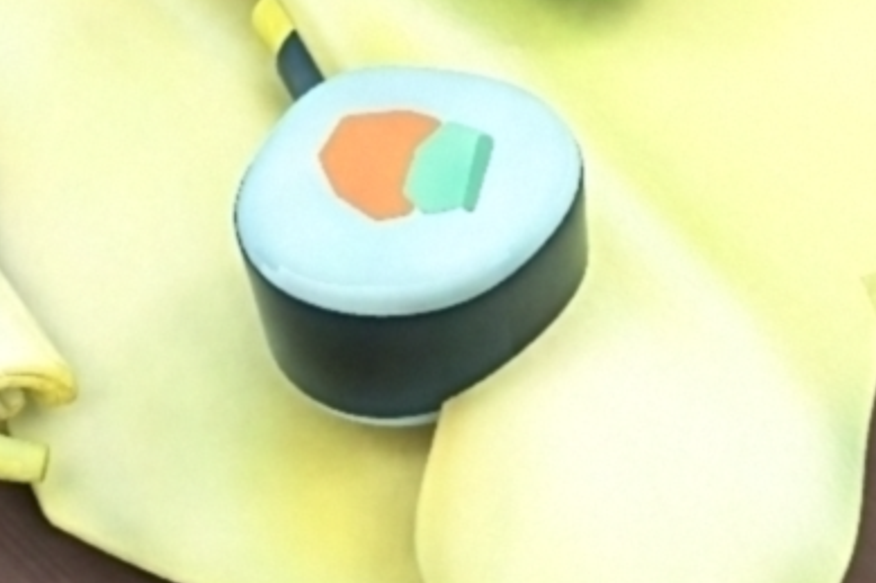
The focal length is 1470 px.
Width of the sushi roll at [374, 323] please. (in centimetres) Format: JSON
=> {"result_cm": 4.0}
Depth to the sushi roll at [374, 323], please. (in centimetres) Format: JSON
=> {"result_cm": 14.5}
